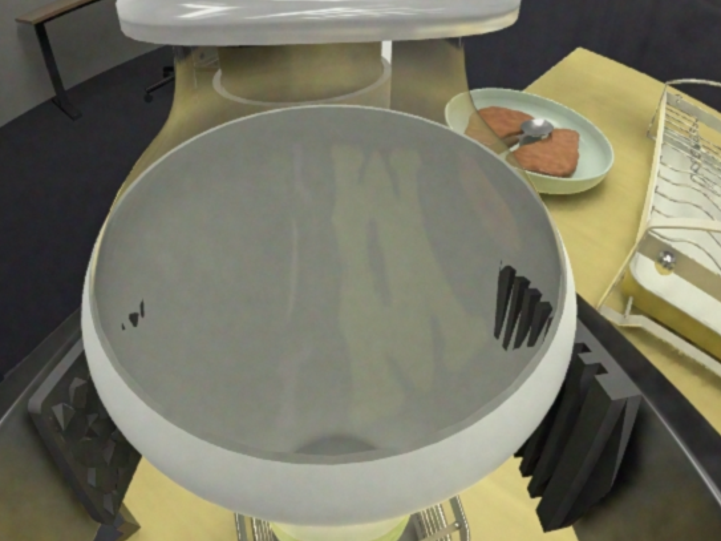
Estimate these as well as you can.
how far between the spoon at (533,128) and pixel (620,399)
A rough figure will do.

Approximately 50 centimeters.

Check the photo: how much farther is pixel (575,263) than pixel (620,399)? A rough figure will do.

By about 30 centimeters.

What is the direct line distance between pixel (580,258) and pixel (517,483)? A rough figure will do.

Approximately 21 centimeters.

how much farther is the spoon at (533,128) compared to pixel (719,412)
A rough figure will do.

Close to 22 centimeters.

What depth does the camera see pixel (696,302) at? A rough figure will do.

About 30 centimeters from the camera.

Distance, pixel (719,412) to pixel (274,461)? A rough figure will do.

Close to 37 centimeters.

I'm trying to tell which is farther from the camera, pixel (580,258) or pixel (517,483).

Pixel (580,258) is the farther one.

